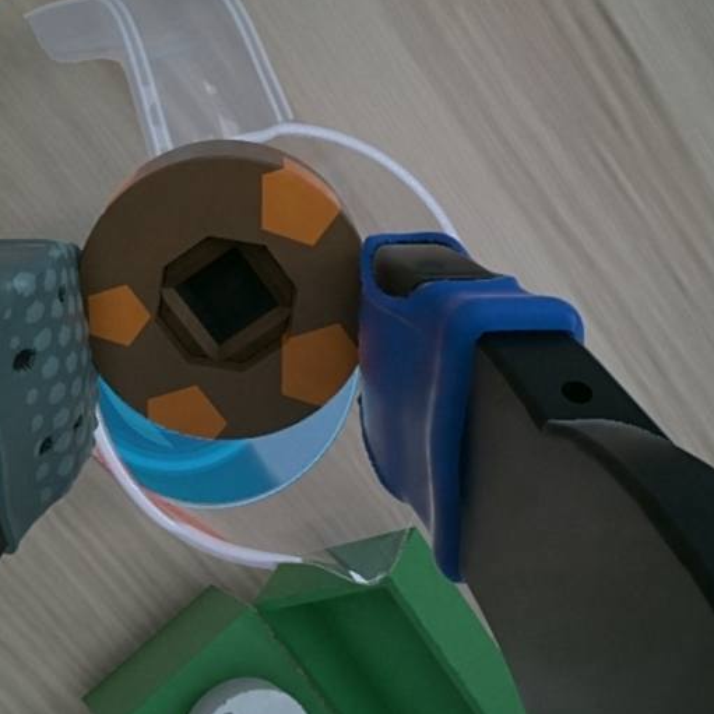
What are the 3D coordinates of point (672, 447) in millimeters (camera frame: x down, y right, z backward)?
(6, 22, -75)

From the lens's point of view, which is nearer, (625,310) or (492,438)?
(492,438)

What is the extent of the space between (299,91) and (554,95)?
0.306 feet

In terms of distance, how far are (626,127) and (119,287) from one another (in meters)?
0.29

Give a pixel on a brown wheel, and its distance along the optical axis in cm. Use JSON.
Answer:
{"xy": [264, 316], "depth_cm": 12.1}

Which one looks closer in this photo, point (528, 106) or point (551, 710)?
point (551, 710)

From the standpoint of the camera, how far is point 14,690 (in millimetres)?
274

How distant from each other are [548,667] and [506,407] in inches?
0.87

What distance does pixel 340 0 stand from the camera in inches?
12.54

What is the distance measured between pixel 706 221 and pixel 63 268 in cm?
32.2

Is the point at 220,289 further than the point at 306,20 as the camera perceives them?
No

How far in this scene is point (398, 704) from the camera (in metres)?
0.29

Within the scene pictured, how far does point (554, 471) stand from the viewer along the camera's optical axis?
8.3cm

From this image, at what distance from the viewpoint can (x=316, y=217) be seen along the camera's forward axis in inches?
4.48

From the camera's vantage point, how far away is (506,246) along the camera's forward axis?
346mm

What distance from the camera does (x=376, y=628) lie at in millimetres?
280

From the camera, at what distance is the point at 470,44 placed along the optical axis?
34.0 centimetres

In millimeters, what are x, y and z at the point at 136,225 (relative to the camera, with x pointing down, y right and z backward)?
(-14, -24, -112)
